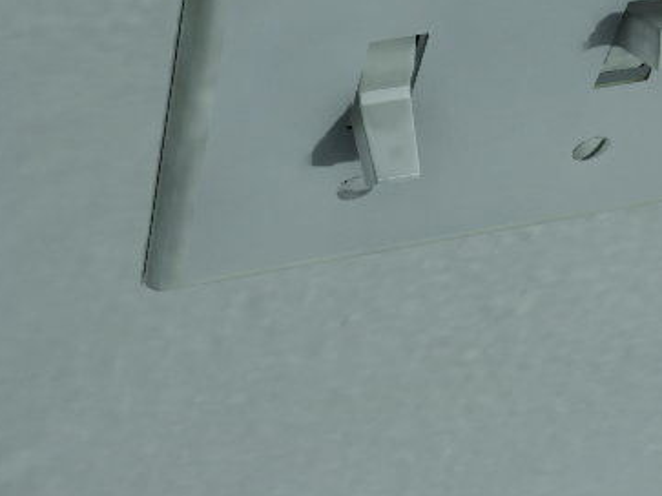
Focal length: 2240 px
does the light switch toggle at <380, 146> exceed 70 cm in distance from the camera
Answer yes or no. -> No
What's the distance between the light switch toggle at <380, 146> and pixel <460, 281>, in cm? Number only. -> 8.1
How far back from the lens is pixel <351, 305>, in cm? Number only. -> 44.4
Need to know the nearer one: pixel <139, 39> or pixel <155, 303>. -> pixel <139, 39>
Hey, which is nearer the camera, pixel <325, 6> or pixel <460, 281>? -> pixel <325, 6>
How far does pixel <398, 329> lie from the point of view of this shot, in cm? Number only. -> 45.9
